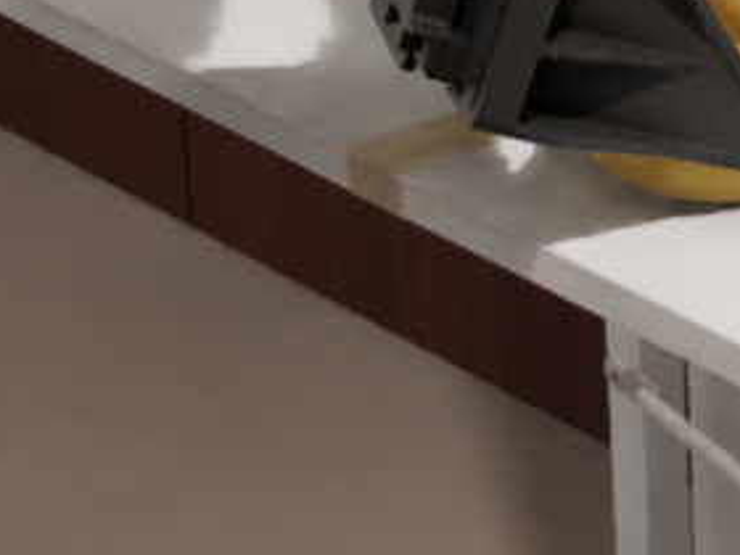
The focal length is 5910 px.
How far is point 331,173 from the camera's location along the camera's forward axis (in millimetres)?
1524

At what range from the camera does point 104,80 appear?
133.45 inches

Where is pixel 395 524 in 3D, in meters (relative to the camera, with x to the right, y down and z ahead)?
(0.013, 0.126, 3.008)

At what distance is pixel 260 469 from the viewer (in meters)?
3.075

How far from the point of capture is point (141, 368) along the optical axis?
3.196 metres

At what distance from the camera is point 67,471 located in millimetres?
3085

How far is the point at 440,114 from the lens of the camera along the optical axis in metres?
1.531

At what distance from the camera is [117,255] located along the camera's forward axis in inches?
131.33

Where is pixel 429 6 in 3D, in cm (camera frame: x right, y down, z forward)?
(1.4, -6.5, 142.4)

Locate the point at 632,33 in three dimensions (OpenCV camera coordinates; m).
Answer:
(0.064, -0.059, 1.431)

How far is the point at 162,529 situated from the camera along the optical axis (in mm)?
3017

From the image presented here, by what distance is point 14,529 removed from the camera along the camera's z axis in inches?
119.18
